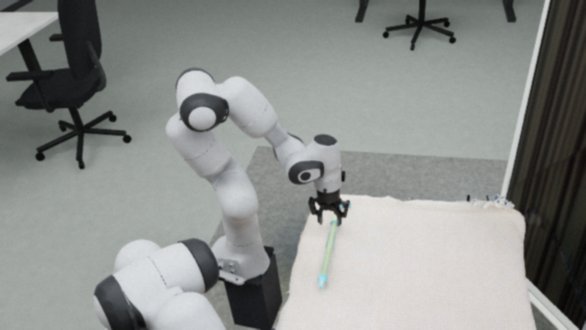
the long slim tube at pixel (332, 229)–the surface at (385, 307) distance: 0.4m
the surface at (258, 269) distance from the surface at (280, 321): 0.2m
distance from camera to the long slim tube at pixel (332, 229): 1.8m
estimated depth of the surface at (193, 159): 1.4m
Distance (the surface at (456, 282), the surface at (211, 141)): 0.9m
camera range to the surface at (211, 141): 1.4m
